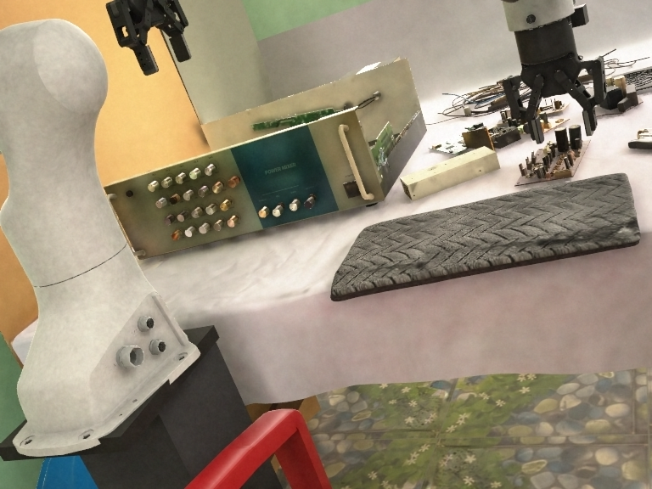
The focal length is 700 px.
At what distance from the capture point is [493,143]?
115.1 centimetres

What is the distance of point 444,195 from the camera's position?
1031mm

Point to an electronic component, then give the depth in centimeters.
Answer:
(491,136), 115.3 centimeters

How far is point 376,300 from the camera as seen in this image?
860 millimetres

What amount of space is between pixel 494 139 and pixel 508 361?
44.0 centimetres

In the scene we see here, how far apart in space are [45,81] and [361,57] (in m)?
1.343

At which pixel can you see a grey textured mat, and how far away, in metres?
(549,222), 0.770 metres

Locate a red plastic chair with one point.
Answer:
[300,453]

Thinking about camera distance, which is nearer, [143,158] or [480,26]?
[143,158]

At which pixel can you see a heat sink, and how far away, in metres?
(429, 183), 1.048 metres

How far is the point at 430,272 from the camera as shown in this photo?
777 mm

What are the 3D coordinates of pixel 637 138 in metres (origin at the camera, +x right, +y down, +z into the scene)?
(0.434, -0.147, 0.973)

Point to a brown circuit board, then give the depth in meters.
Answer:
(548,161), 0.966 meters

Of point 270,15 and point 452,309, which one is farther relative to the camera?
point 270,15

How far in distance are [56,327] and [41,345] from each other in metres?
0.025

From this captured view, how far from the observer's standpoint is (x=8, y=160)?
676 mm

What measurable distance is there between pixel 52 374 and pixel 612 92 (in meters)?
0.918

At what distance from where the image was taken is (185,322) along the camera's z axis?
964 millimetres

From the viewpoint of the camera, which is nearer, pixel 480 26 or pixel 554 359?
pixel 554 359

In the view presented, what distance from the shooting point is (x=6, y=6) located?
4.021 ft

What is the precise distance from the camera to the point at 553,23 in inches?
36.32

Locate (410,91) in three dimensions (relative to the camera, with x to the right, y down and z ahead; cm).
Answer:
(16.5, -29.9, 136.1)
